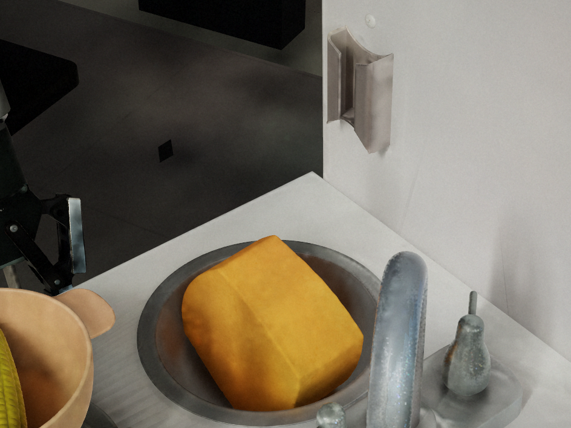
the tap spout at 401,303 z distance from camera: 471 mm
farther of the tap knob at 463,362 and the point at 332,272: The point at 332,272
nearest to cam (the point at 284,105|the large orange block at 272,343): The large orange block at 272,343
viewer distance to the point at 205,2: 2624 mm
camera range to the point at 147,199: 2189 mm
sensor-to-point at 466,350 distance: 602 mm
